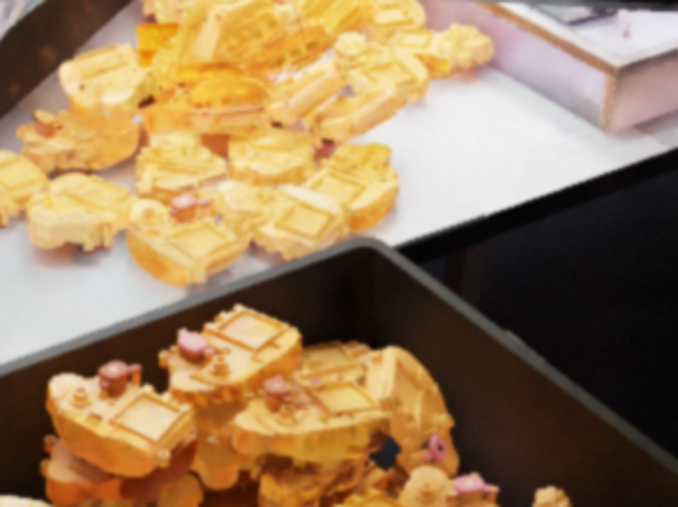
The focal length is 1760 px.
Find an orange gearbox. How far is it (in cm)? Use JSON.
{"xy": [353, 180], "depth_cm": 150.3}
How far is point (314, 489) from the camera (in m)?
1.203
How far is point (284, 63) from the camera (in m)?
1.672
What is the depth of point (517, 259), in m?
2.889
